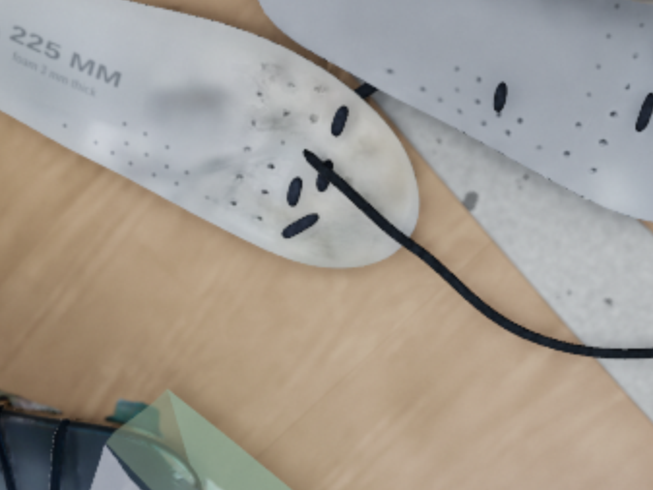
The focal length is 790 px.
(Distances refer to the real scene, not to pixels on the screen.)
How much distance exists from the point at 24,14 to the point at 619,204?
0.263 m

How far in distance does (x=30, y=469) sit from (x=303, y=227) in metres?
0.189

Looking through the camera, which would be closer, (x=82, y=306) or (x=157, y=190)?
(x=157, y=190)

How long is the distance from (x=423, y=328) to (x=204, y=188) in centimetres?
11.4

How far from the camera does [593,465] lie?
0.355 metres

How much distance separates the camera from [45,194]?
384 millimetres

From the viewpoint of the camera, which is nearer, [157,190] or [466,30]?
[466,30]

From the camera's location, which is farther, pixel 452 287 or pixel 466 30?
pixel 452 287

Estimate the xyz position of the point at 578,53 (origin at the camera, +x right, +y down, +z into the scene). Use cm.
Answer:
(10.0, -7.6, 30.6)

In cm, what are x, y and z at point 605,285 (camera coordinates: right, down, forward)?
(12.2, 1.8, 33.4)

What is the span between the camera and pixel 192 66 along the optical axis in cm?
34.3

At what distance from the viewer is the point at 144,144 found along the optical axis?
35.6cm

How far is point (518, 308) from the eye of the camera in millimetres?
346

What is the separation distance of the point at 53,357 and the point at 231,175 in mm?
134

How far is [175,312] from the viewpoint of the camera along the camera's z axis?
15.11 inches

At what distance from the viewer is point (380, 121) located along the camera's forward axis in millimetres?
334

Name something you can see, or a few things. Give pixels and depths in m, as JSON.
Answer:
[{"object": "black shoelace", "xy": [438, 264], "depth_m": 0.347}, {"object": "grey insole", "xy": [111, 76], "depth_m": 0.353}]

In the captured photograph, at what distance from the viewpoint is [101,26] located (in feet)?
1.145
